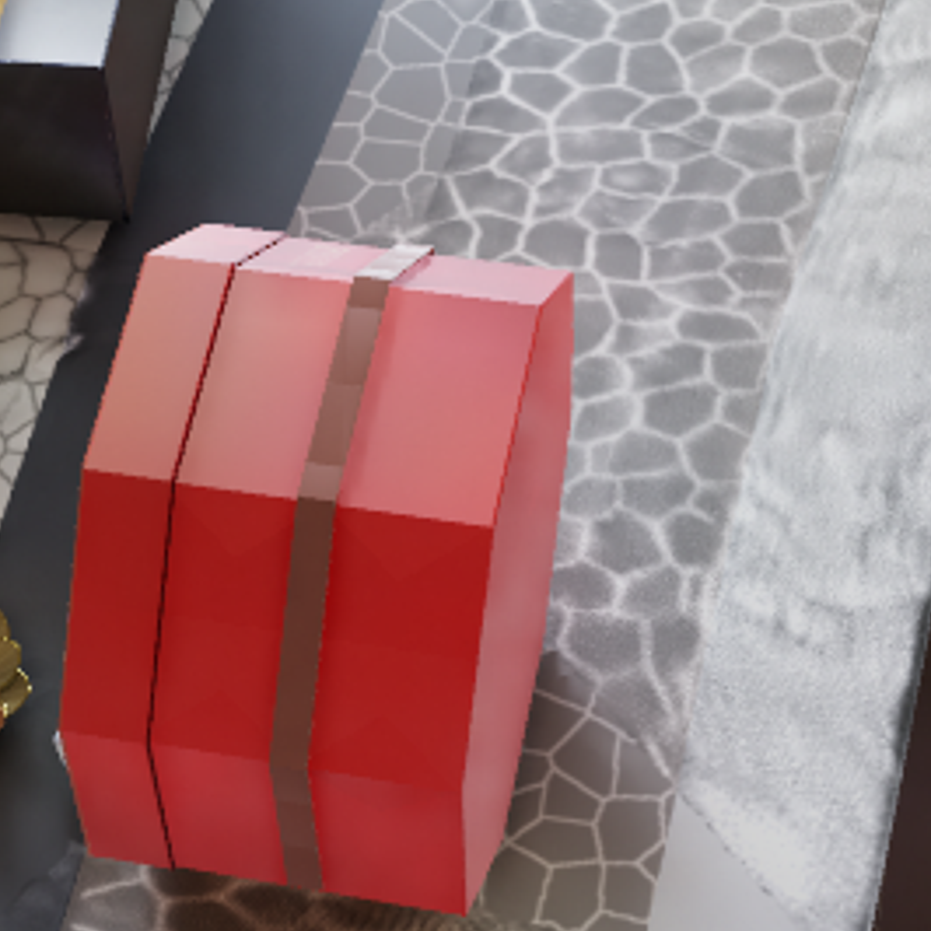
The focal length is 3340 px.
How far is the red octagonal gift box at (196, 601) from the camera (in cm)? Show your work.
True size ~ 26.8 cm
Opposite edges: (154, 867), (256, 231)
Apparent size = sqrt((256 - 154)**2 + (867 - 231)**2) = 644 px
Distance = focal length * true size / apparent size = 3340 * 26.8 / 644 = 139.0 cm
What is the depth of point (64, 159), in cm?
165.8
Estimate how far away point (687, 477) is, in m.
1.568
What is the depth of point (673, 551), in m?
1.547
